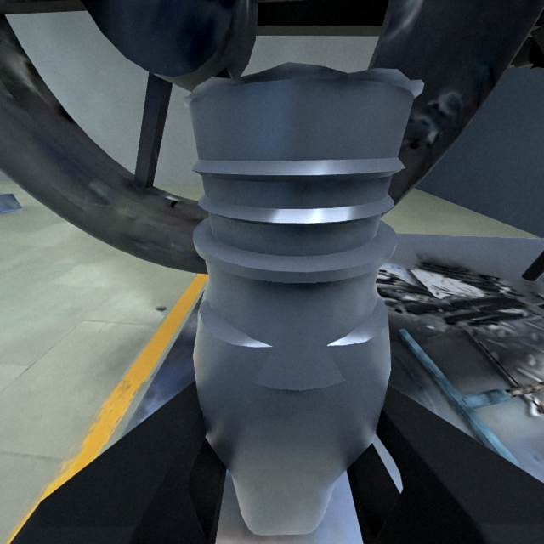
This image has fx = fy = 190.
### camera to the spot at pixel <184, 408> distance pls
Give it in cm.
I'd say 5.3 cm.

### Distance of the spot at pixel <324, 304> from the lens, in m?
Its depth is about 0.034 m.

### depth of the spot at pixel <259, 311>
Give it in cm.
The camera is 3.6 cm from the spot at pixel <259, 311>.

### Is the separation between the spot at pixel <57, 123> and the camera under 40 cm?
yes

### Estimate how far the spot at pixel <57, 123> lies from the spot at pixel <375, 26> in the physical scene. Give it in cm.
Approximately 39.7 cm.

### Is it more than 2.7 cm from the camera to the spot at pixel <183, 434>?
yes

